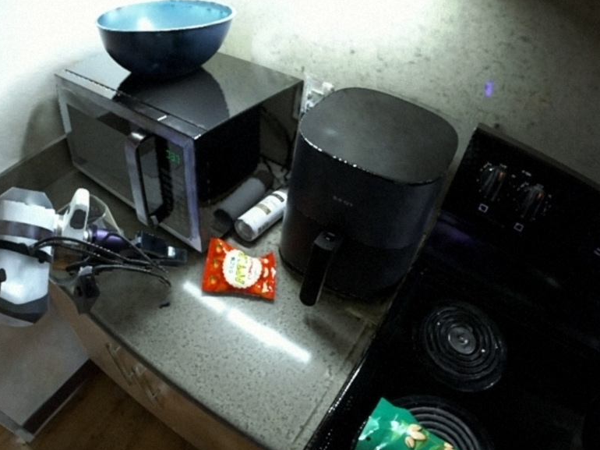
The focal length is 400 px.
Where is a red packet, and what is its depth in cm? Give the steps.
Position in the image: (250, 277)
Edges: (205, 263), (275, 272)
Size in pixels = sqrt((275 - 205)**2 + (272 - 263)**2) = 71 px
Physical size ~ 13.2 cm
Distance from the camera = focal length * physical size / size in pixels = 400 * 13.2 / 71 = 74.4 cm
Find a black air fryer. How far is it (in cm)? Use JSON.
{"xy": [369, 218], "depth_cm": 60.9}
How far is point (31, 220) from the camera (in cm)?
39.6
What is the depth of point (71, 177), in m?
0.85
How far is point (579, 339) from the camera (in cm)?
68.5
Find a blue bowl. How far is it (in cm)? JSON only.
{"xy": [183, 26], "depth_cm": 78.4}
